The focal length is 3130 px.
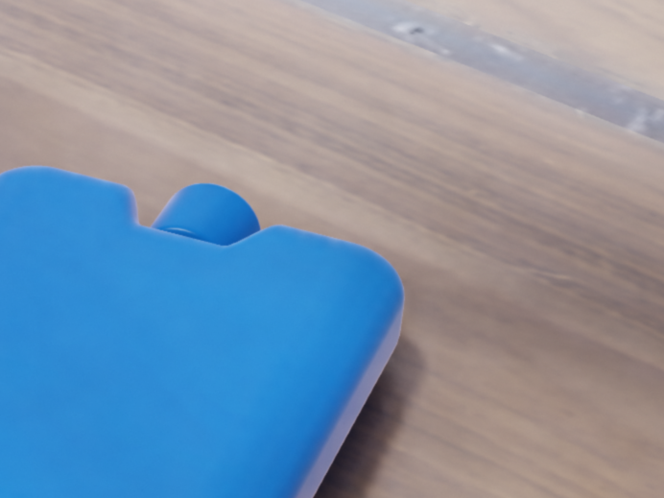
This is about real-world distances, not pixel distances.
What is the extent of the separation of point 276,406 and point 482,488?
1.96 inches

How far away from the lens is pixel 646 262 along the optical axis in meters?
0.666

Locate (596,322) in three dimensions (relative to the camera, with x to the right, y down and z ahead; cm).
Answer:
(5.4, 1.5, 64.4)

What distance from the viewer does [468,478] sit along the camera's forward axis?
595 mm

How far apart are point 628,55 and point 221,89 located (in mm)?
101

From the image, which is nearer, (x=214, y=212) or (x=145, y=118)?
(x=214, y=212)

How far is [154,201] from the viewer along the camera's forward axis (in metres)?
0.667

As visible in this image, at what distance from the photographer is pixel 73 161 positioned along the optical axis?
0.678 m

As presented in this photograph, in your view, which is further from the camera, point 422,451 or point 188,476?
point 422,451

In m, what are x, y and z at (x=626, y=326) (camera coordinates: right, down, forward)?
(0.061, 0.016, 0.644)

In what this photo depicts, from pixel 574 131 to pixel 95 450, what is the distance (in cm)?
19.9

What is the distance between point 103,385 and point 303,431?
0.037 meters

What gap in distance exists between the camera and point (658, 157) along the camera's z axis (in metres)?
0.704

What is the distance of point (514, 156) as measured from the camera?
27.47 inches

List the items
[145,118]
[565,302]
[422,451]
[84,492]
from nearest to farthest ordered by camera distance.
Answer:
1. [84,492]
2. [422,451]
3. [565,302]
4. [145,118]

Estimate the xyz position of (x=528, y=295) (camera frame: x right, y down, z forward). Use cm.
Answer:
(4.1, 1.0, 65.1)

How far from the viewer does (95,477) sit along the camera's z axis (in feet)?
1.775

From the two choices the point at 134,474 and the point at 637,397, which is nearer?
the point at 134,474

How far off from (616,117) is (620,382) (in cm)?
10.7

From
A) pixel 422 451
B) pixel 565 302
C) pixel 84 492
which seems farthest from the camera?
pixel 565 302

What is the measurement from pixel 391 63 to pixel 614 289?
10.0 cm

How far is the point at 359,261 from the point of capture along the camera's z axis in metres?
0.609

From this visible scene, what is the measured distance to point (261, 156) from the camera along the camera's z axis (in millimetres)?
687
